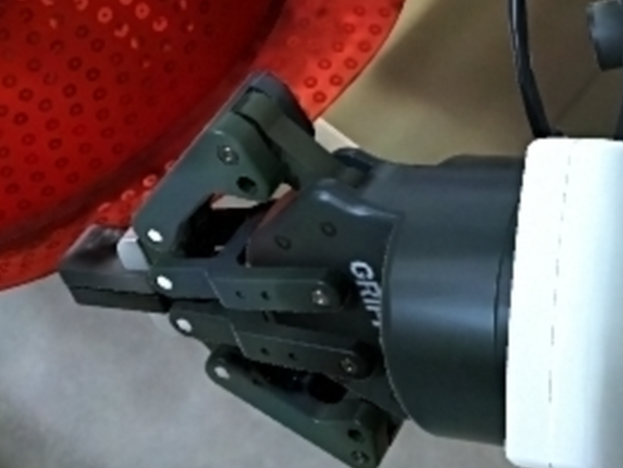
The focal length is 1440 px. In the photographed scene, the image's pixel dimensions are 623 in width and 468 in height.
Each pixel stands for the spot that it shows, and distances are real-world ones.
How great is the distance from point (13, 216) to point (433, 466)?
192 mm

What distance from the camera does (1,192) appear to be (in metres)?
0.46

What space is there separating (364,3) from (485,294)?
18.5 centimetres

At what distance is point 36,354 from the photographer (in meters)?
0.56

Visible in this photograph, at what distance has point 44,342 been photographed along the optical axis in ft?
1.86

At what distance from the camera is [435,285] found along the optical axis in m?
0.34

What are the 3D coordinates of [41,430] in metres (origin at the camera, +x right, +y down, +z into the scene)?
(-0.103, 0.075, 0.557)

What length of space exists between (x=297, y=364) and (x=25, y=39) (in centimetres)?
12.7

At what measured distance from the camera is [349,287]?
374 mm

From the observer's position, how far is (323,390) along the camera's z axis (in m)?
0.44

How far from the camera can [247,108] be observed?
1.189ft

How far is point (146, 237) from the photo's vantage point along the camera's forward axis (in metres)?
0.40

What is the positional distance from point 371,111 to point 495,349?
0.85 metres

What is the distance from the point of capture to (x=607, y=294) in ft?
0.87

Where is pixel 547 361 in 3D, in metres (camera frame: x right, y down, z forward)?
(0.044, 0.024, 0.266)

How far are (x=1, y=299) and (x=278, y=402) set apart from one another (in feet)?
0.61

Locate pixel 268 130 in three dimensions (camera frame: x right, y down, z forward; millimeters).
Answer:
(-11, -26, 363)
